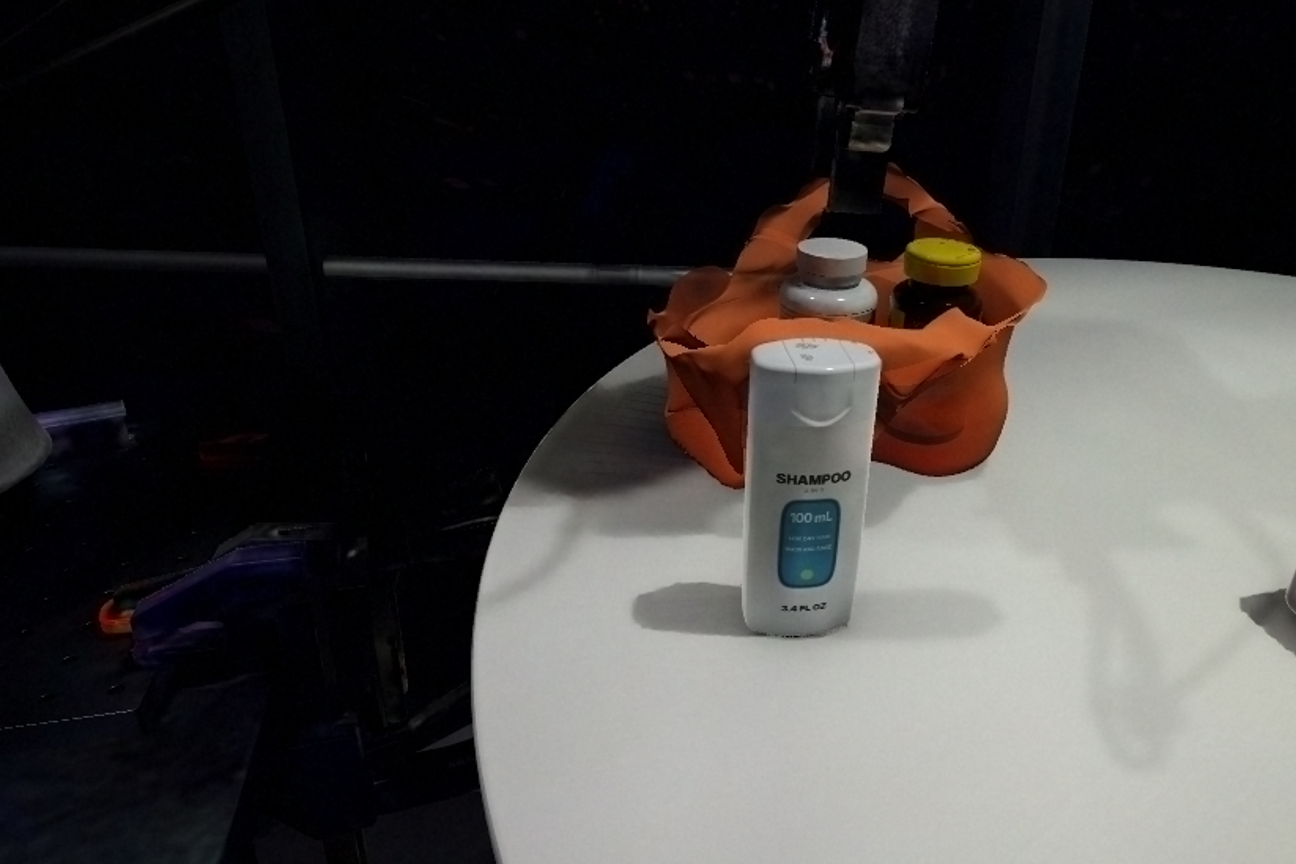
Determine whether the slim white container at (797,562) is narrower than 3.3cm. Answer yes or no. No.
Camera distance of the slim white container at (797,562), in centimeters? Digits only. 35.8
